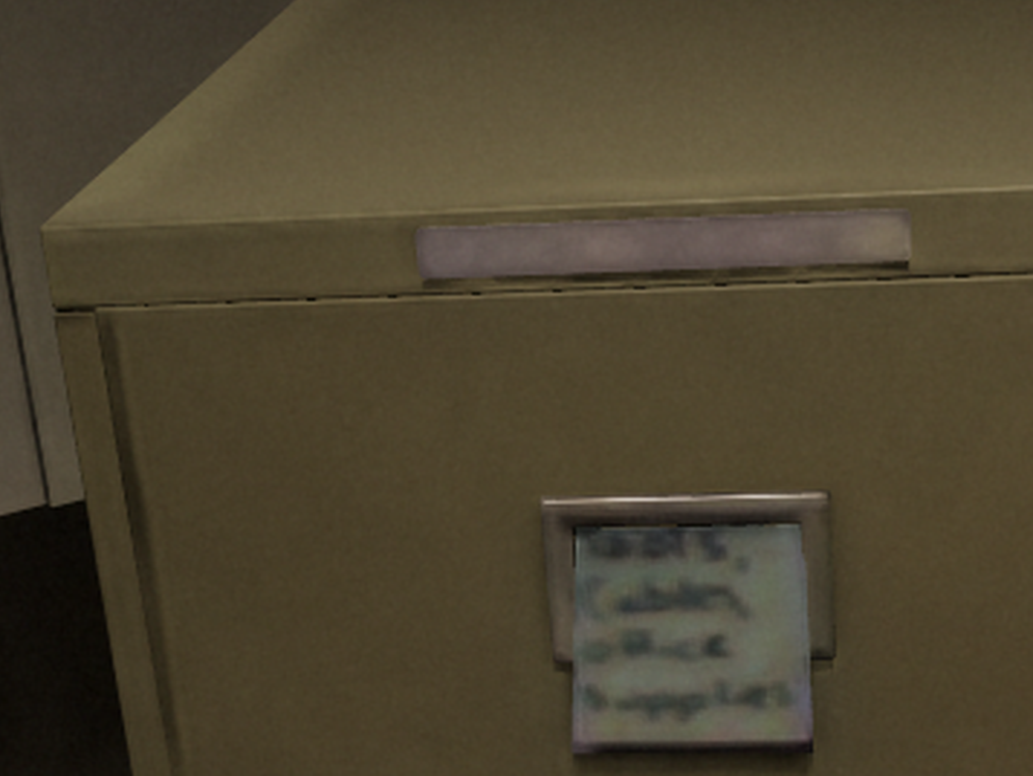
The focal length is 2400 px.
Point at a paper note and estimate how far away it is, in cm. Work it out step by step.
Pixel: (658, 606)
Opposite edges: (573, 638), (807, 638)
Size in the image = 807 - 573 = 234 px
Physical size ≈ 7.4 cm
Distance from the camera = focal length × physical size / size in the image = 2400 × 7.4 / 234 = 75.9 cm
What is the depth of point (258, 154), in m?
0.797
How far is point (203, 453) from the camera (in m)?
0.760
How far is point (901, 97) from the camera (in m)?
0.804
